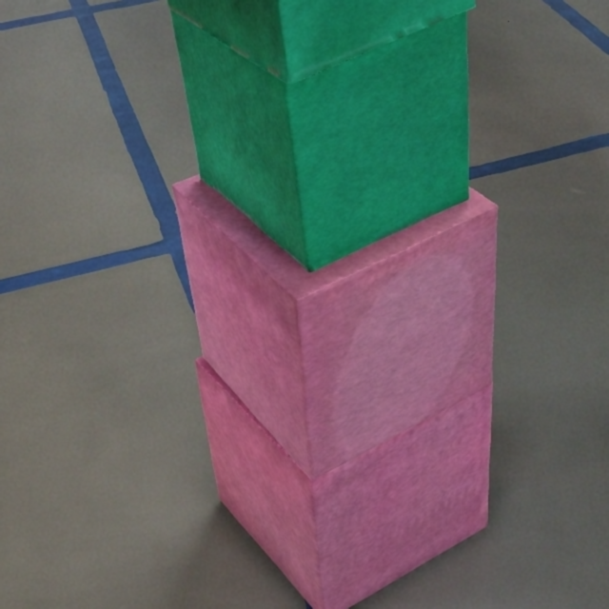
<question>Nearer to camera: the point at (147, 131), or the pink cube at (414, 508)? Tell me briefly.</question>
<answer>I'd say the pink cube at (414, 508).</answer>
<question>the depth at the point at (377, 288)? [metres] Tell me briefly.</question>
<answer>The depth is 0.274 m.</answer>
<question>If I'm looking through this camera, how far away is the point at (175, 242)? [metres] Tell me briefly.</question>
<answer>It's 0.488 m away.</answer>
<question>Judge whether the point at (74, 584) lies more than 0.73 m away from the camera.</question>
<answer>no</answer>
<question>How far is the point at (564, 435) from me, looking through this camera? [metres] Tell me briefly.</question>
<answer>I'd say 0.386 m.</answer>
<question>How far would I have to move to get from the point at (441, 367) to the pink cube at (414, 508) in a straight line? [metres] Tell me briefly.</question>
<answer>approx 0.049 m</answer>
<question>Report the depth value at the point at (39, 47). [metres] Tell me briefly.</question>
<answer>About 0.642 m from the camera.</answer>
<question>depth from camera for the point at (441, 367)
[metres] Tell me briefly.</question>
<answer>Close to 0.303 m.</answer>
